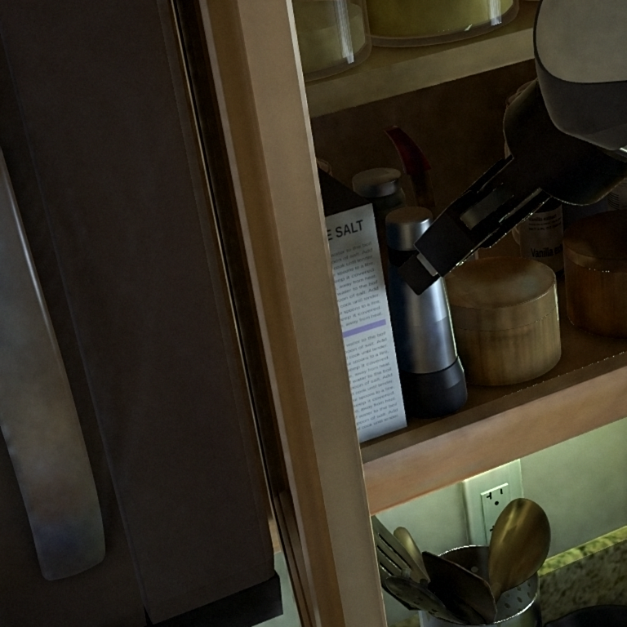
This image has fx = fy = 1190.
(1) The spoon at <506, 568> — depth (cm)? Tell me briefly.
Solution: The estimated depth of the spoon at <506, 568> from the camera is 118.6 cm.
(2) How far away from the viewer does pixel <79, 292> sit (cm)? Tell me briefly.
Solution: Pixel <79, 292> is at a depth of 54.2 cm.
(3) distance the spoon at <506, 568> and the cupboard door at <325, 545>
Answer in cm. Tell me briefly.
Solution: The Euclidean distance from the spoon at <506, 568> to the cupboard door at <325, 545> measures 88.8 cm.
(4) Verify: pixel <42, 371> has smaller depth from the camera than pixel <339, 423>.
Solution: no
